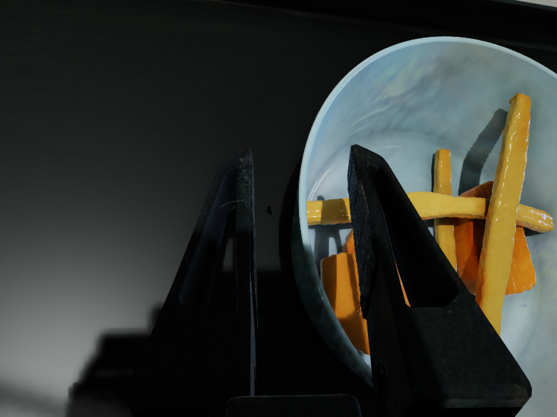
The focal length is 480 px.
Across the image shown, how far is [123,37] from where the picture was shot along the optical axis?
0.17 metres

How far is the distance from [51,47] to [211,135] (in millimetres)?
63

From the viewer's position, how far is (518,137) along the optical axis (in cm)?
15.6

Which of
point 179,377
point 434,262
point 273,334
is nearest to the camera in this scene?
point 179,377

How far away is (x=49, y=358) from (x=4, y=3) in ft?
0.40

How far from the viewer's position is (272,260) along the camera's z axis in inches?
6.43

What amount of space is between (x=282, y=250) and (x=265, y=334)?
29mm

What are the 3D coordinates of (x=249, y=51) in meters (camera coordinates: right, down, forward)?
(-0.011, -0.062, 0.187)

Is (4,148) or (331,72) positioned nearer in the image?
(4,148)

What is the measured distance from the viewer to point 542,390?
5.78 inches

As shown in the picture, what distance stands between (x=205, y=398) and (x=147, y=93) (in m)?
0.13

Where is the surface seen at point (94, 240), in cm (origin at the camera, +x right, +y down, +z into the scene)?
(-5.8, 1.0, 14.9)

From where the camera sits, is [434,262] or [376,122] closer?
[434,262]

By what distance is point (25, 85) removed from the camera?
0.16 meters

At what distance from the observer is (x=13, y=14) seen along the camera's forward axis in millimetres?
165

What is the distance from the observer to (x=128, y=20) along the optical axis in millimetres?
177

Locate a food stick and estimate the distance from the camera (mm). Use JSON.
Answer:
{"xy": [513, 181], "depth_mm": 155}

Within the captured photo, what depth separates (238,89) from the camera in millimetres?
180
